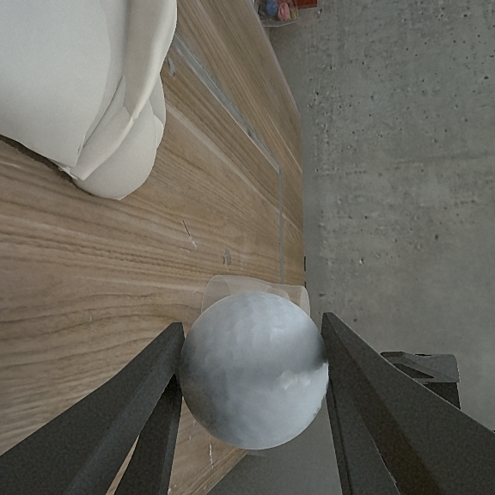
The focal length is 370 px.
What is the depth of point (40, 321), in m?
0.22
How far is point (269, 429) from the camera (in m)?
0.09
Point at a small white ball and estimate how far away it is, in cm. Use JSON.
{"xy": [254, 404], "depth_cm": 8.6}
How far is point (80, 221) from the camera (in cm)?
25.3
